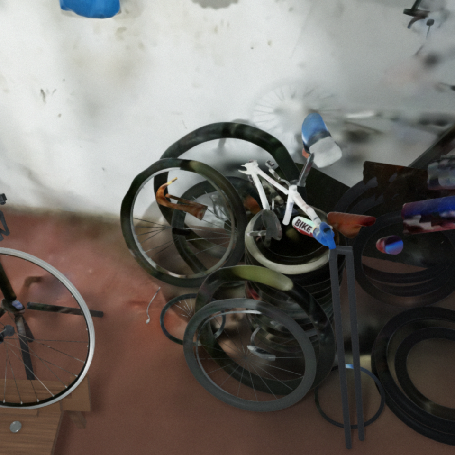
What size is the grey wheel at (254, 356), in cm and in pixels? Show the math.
Real size ≈ 55.3 cm
Opposite edges: (187, 323), (311, 385)
Apparent size = √((311 − 187)² + (385 − 323)²) = 139 px
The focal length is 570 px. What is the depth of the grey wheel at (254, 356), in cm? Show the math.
Depth = focal length × real size ÷ apparent size = 570 × 55.3 ÷ 139 = 226.8 cm
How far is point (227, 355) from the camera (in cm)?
256.2
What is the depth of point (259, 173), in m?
2.247
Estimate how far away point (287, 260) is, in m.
2.220
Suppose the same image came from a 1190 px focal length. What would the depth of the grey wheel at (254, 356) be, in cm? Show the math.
Depth = focal length × real size ÷ apparent size = 1190 × 55.3 ÷ 139 = 473.4 cm
